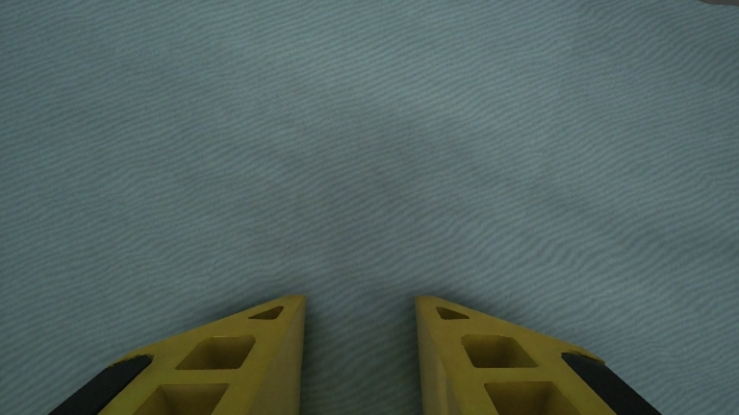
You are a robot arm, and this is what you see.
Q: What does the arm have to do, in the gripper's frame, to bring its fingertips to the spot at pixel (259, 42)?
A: Left: 2.8 centimetres, up: 6.0 centimetres, forward: 3.4 centimetres
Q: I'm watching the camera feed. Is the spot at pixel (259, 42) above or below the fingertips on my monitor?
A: Above
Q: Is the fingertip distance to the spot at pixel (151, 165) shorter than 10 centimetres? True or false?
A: True
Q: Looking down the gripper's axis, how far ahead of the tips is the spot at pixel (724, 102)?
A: 3.1 centimetres
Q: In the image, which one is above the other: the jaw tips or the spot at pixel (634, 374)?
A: The jaw tips
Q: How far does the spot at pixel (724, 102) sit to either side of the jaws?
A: Right: 9.9 centimetres
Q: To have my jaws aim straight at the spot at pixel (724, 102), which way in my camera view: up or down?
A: Up
